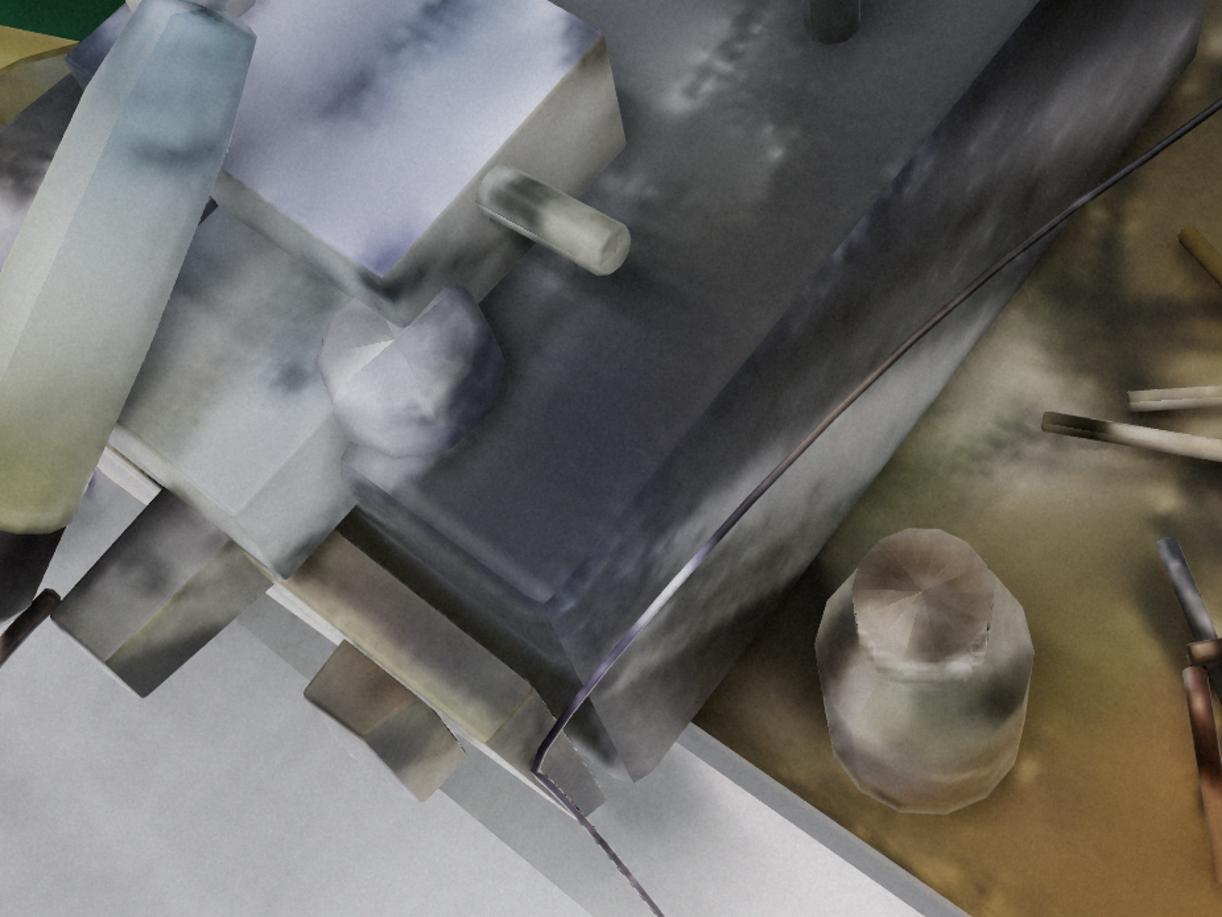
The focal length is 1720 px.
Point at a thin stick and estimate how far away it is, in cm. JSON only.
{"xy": [1169, 401], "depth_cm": 26.5}
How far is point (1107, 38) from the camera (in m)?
0.25
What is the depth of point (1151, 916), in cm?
23.4
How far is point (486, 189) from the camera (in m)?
0.20
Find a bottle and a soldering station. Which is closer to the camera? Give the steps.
Bottle: pixel (946, 655), depth ≈ 20.6 cm
Soldering station: pixel (709, 37), depth ≈ 22.7 cm
Depths: 20.6 < 22.7
Closer to the camera: bottle
